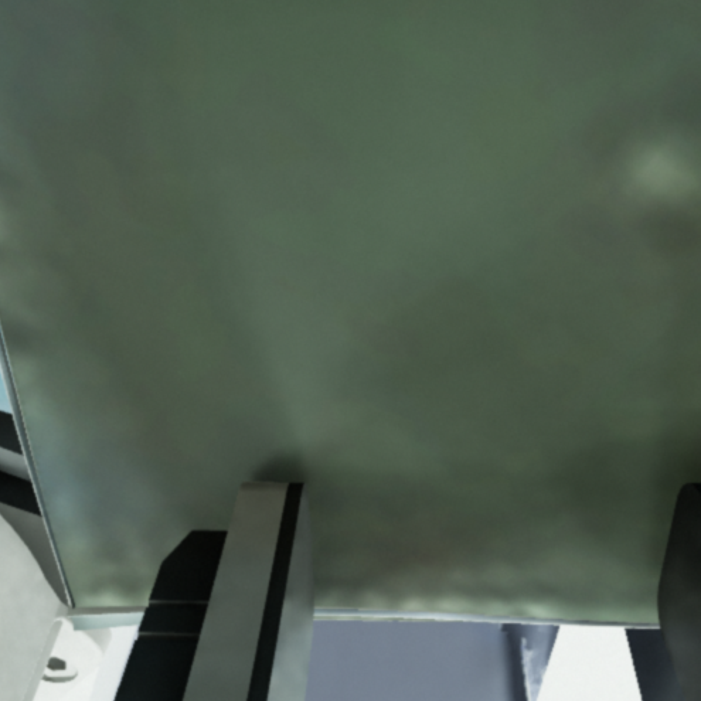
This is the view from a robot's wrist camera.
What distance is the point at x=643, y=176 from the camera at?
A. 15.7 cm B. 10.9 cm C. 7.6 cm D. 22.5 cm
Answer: C
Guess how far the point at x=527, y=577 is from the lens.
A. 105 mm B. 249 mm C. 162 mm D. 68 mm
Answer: A
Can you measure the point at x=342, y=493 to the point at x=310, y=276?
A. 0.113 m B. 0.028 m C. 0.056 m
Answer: B
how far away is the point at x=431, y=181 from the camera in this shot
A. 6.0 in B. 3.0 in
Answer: B
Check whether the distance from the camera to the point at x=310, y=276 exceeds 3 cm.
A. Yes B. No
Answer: A
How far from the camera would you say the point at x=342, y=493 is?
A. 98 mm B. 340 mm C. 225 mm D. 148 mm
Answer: A
